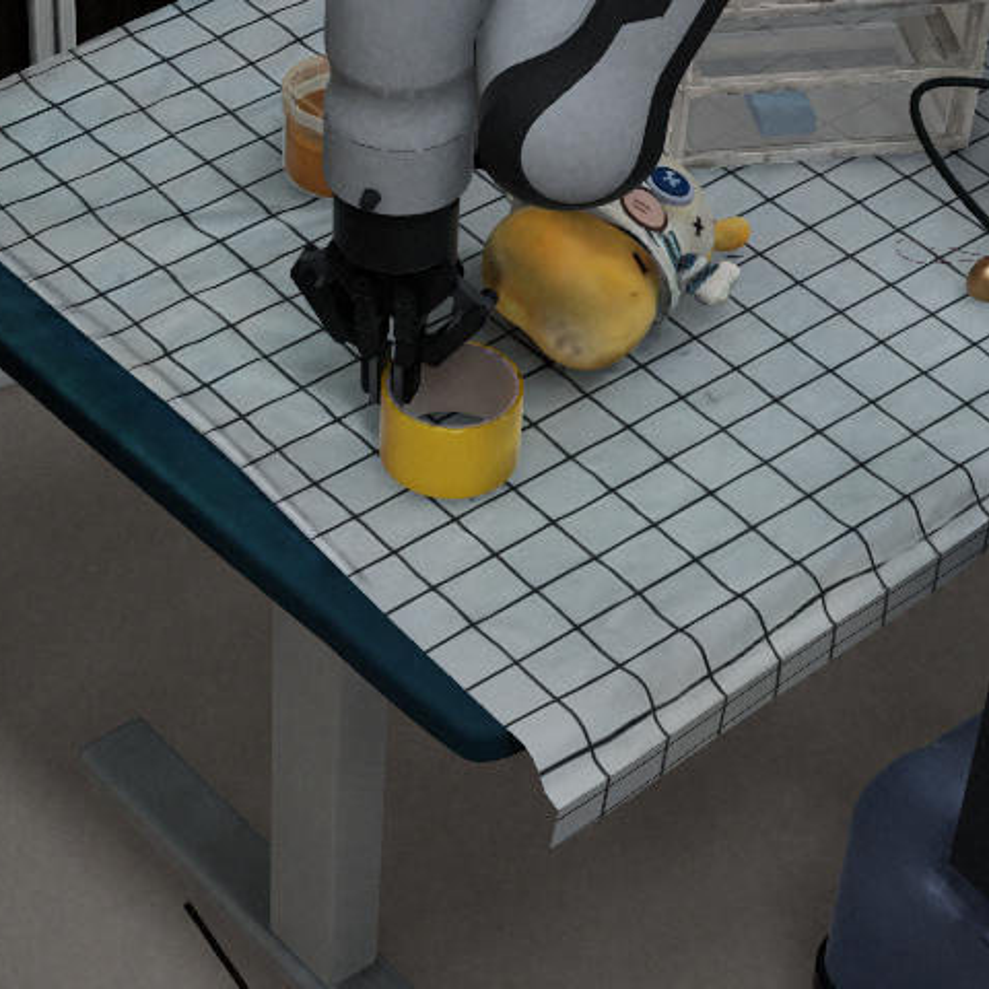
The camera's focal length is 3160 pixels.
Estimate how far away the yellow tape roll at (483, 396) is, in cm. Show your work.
Physical size ~ 8.5 cm
Opposite edges: (381, 419), (520, 419)
Size in the image = 520 - 381 = 139 px
Depth = focal length * physical size / size in the image = 3160 * 8.5 / 139 = 193.2 cm
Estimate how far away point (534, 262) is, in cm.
200.2
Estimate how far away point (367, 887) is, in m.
2.46
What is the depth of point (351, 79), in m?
1.76
